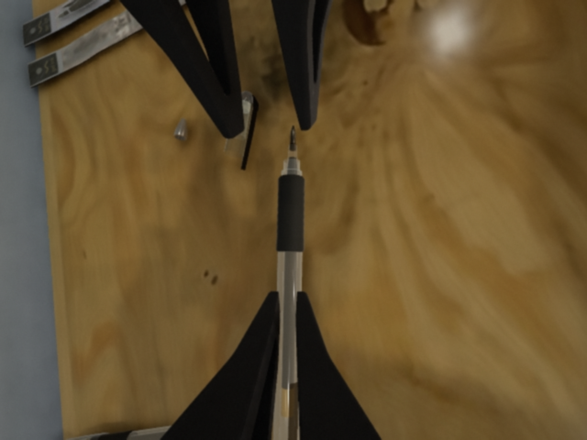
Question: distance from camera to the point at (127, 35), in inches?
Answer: Depth: 10.0 inches.

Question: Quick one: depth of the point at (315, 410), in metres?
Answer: About 0.060 metres from the camera.

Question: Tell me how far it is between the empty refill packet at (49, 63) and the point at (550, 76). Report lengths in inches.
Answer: Somewhere around 14.5 inches.

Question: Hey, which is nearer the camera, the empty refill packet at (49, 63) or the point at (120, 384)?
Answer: Looks like the point at (120, 384).

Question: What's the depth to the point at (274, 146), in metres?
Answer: It's about 0.200 metres away.

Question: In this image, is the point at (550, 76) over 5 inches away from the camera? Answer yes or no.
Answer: yes

